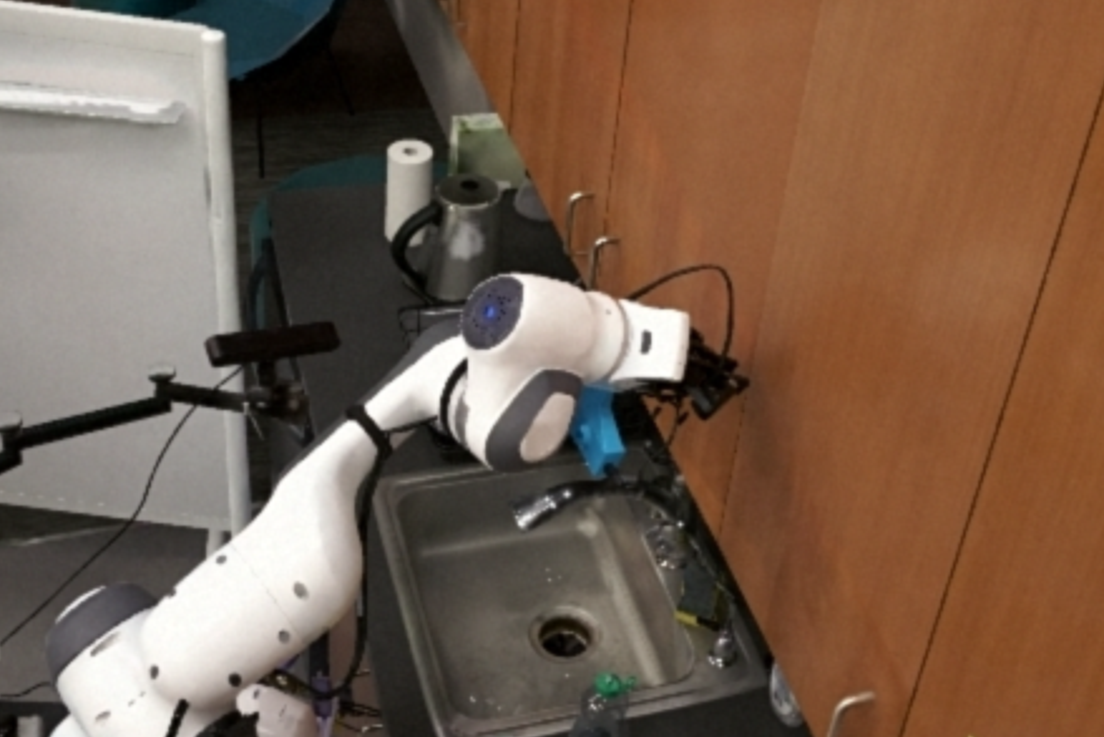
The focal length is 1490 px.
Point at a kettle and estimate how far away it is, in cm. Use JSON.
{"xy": [476, 227], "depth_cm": 273.7}
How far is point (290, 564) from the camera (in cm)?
122.5
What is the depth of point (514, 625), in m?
2.381
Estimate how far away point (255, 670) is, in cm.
121.9
